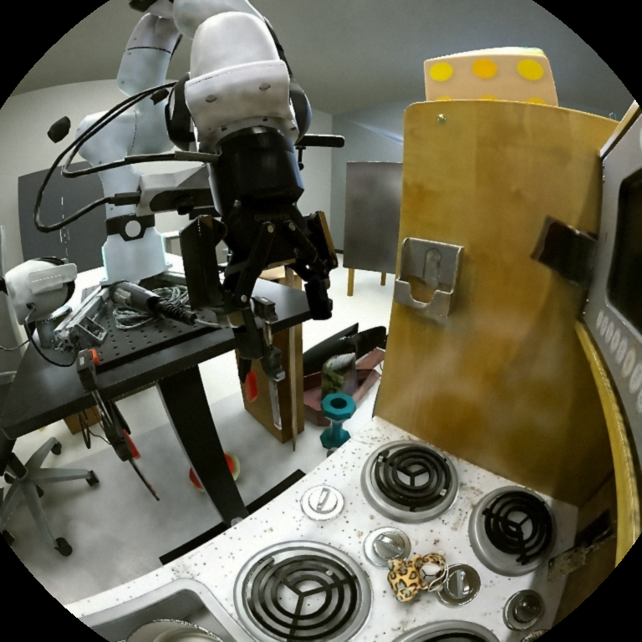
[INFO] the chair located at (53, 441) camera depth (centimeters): 65.8
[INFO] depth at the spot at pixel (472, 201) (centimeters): 22.9
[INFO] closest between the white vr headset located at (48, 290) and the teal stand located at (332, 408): white vr headset
